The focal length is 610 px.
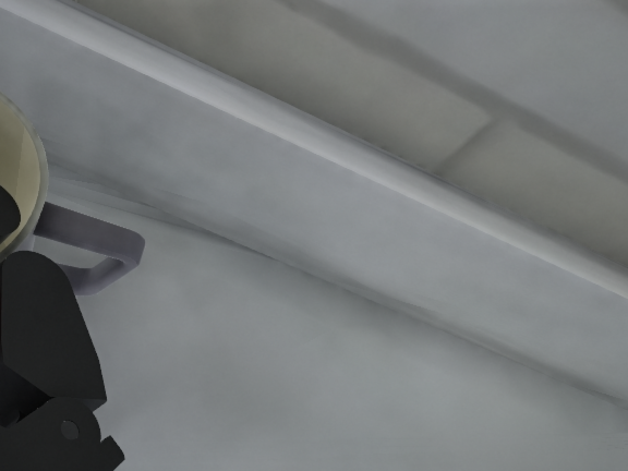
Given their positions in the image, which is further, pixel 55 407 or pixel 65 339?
pixel 65 339

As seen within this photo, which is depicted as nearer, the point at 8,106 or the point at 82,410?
the point at 82,410

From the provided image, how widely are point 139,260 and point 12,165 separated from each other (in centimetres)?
7.0

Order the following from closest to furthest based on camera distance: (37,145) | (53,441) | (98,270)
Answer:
(53,441)
(37,145)
(98,270)

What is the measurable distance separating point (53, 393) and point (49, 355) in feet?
0.041

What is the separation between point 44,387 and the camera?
18.3cm

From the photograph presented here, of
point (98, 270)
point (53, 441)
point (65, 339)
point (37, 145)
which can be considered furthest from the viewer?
point (98, 270)

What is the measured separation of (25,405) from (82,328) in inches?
1.23

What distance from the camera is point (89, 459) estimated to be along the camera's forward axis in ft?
0.587

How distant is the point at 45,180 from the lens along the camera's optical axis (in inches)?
8.93

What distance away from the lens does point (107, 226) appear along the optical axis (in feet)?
0.801

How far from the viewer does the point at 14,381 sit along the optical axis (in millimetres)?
180

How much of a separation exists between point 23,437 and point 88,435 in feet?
0.068

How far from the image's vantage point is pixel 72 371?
19.5 cm

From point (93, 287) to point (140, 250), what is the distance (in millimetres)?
41

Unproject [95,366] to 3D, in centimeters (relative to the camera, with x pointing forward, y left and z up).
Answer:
(20.3, 7.2, -4.3)

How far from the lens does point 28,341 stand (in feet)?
0.617

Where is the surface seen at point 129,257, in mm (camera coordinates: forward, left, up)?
(245, 74, -9)

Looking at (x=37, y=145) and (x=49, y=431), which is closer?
(x=49, y=431)

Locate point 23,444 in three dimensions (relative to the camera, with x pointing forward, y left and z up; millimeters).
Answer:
(165, 78, -56)

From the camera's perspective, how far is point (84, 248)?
0.239 metres

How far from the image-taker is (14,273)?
0.199 m
